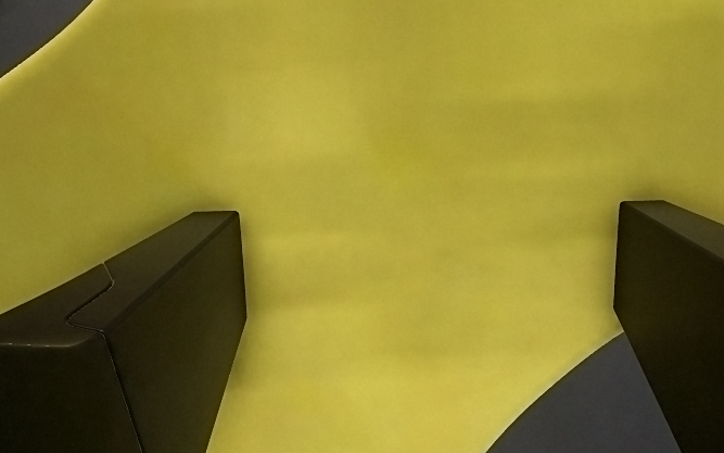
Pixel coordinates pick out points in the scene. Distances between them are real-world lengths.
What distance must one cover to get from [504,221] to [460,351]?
2.5cm

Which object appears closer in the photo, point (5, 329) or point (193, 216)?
point (5, 329)

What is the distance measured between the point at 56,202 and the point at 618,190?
0.300ft

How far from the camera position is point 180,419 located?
0.264 feet

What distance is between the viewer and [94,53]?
0.090 m

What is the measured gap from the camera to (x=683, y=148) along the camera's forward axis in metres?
0.090

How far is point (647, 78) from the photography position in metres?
0.086

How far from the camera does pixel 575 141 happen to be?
90 millimetres

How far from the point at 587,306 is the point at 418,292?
30 millimetres

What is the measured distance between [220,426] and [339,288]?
35 mm

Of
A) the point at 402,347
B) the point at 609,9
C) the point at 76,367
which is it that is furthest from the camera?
the point at 402,347

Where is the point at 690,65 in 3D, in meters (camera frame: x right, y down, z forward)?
(0.052, -0.025, 0.085)

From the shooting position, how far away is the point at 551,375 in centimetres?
10.4

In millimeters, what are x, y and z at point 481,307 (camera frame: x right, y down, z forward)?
(21, 14, 101)

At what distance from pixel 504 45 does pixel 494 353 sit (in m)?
0.054

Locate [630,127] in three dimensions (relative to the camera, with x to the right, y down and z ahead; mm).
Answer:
(43, -16, 89)

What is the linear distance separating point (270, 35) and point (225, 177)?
0.024 metres

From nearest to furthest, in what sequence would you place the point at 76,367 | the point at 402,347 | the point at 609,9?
the point at 76,367 → the point at 609,9 → the point at 402,347

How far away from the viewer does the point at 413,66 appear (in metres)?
0.088

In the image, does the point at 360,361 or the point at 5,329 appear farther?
the point at 360,361

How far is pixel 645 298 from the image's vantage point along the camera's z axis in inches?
3.49

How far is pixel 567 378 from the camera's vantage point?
466 millimetres
